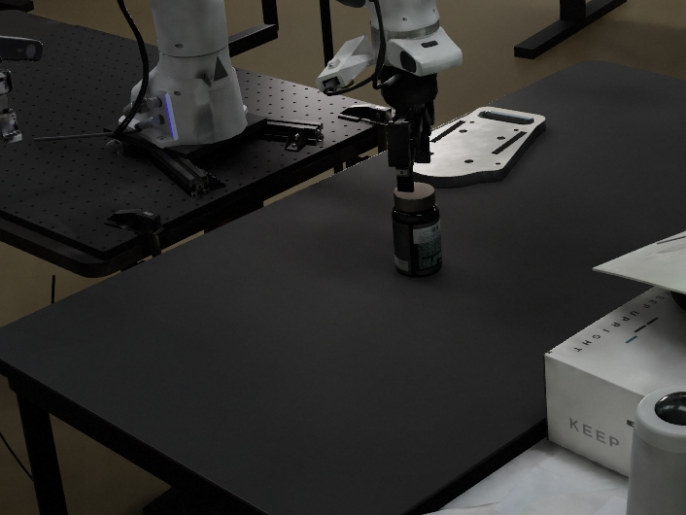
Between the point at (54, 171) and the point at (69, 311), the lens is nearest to the point at (69, 311).
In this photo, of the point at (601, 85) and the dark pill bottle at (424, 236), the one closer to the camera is the dark pill bottle at (424, 236).
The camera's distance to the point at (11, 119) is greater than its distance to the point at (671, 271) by 1.4 ft.
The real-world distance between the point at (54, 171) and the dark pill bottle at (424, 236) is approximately 2.4 ft.
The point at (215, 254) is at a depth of 7.2 ft.
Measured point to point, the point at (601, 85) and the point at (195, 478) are 4.1 ft apart.
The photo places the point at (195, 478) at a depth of 5.7 ft.
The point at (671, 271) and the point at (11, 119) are 3.0 ft apart.
